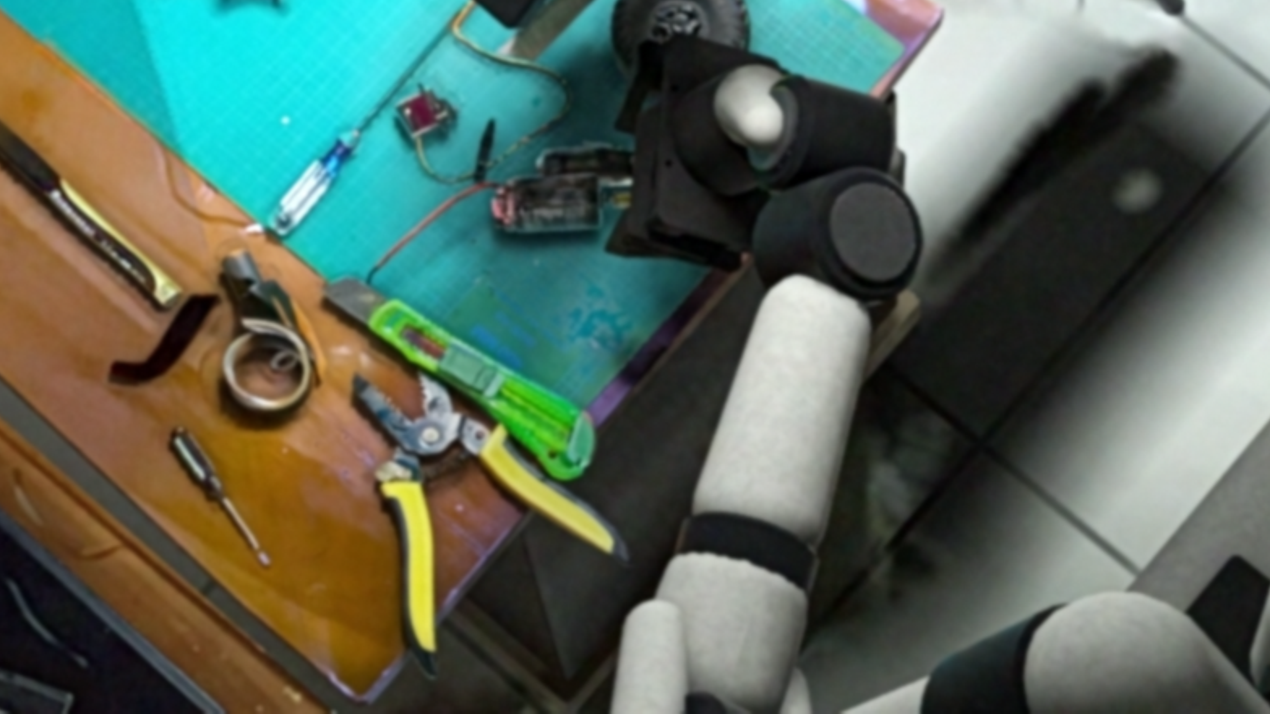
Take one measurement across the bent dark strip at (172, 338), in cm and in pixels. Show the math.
Real size ≈ 6.6 cm
Endpoints: (126, 379), (220, 297)
Size in pixels = sqrt((220 - 126)^2 + (379 - 297)^2) = 125 px
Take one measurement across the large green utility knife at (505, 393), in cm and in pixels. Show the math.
Real size ≈ 15.1 cm
Endpoints: (371, 287), (590, 460)
Size in pixels = sqrt((590 - 371)^2 + (460 - 287)^2) = 279 px
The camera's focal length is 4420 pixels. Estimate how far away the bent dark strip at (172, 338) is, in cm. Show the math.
Depth = focal length * real size / size in pixels = 4420 * 6.6 / 125 = 233.4 cm
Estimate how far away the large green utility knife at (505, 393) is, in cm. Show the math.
Depth = focal length * real size / size in pixels = 4420 * 15.1 / 279 = 239.2 cm
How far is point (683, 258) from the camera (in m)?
2.213
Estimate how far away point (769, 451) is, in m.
2.005
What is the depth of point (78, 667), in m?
2.269
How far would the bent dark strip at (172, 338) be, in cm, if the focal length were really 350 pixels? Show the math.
Depth = focal length * real size / size in pixels = 350 * 6.6 / 125 = 18.5 cm
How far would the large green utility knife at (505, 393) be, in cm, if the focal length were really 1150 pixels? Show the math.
Depth = focal length * real size / size in pixels = 1150 * 15.1 / 279 = 62.2 cm
